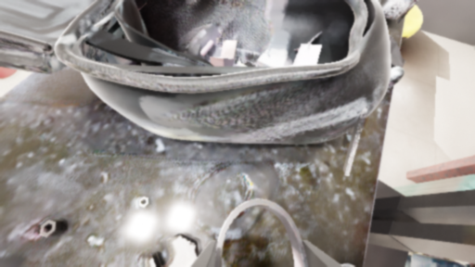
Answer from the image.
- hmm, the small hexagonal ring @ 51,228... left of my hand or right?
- left
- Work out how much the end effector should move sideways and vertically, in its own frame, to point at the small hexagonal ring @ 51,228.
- 0.166 m to the left; 0.025 m down
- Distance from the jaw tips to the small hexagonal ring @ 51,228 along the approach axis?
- 0.049 m
